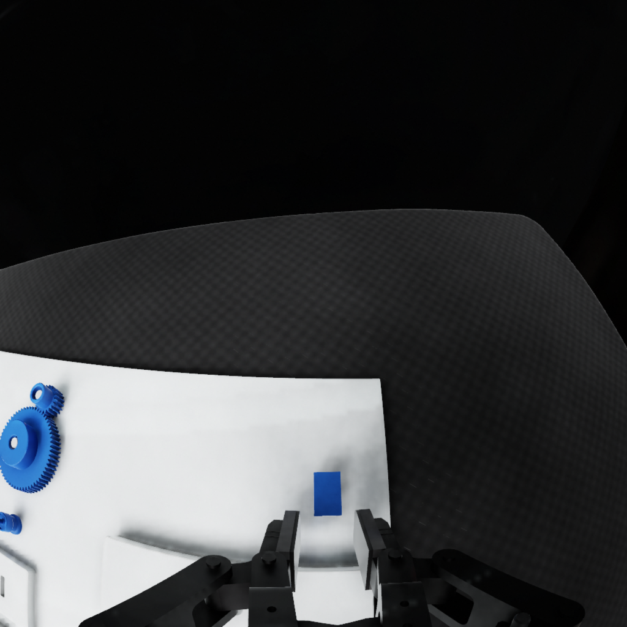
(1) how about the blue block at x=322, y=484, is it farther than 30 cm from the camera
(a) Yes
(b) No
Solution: b
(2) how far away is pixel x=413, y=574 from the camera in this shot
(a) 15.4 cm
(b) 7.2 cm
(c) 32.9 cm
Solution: b
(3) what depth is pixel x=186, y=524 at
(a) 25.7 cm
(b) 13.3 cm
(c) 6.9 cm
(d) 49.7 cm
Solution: b
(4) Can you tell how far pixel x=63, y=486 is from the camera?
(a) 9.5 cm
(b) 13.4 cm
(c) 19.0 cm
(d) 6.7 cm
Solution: b
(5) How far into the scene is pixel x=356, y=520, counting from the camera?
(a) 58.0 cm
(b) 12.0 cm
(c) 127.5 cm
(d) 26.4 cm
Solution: b
